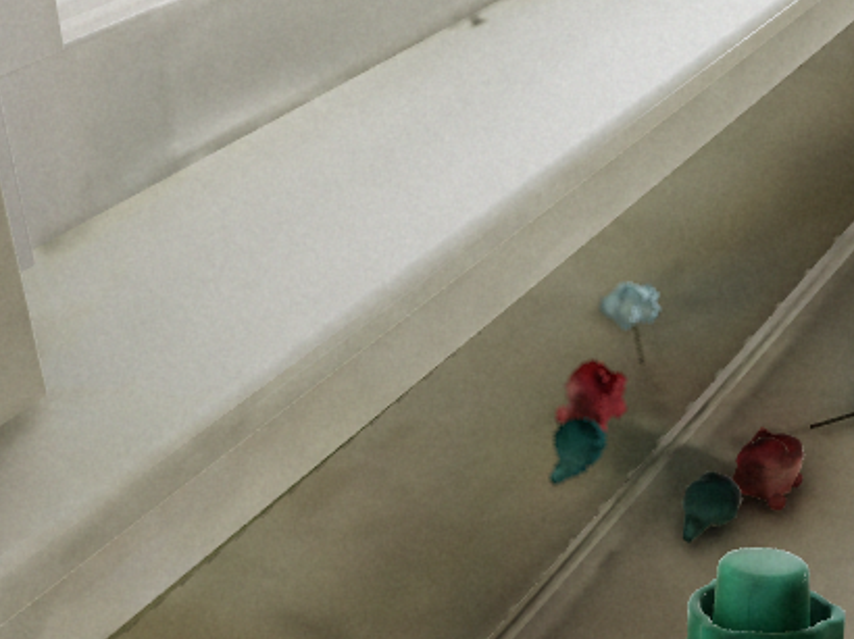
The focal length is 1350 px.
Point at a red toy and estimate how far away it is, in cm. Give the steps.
Location: (767, 479)
Edges: (754, 497), (787, 435)
Apparent size = √((787 − 754)² + (497 − 435)²) = 70 px
True size ≈ 3.7 cm
Depth = focal length × true size ÷ apparent size = 1350 × 3.7 ÷ 70 = 71.4 cm
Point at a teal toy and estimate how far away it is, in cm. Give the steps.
Location: (721, 502)
Edges: (685, 514), (736, 487)
Apparent size = √((736 − 685)² + (514 − 487)²) = 58 px
True size ≈ 3.0 cm
Depth = focal length × true size ÷ apparent size = 1350 × 3.0 ÷ 58 = 69.8 cm
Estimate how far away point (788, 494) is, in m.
0.72
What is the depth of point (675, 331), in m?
0.68
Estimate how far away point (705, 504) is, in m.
0.68
